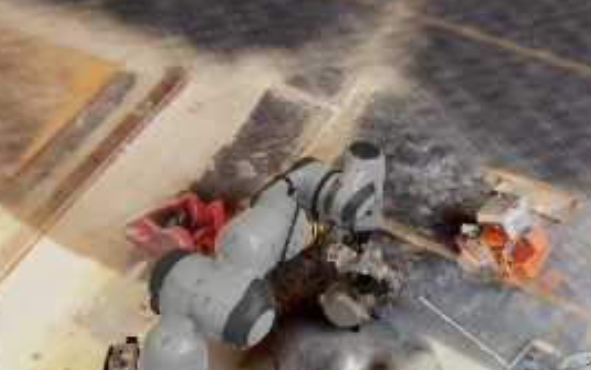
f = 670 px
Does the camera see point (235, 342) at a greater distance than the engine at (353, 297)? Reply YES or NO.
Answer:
NO.
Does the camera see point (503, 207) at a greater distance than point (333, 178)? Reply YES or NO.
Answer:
YES.
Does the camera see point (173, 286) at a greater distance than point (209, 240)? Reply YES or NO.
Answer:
NO.
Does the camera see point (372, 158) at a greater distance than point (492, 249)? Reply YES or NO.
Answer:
NO.
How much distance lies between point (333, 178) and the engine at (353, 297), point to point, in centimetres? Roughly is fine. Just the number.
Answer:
41
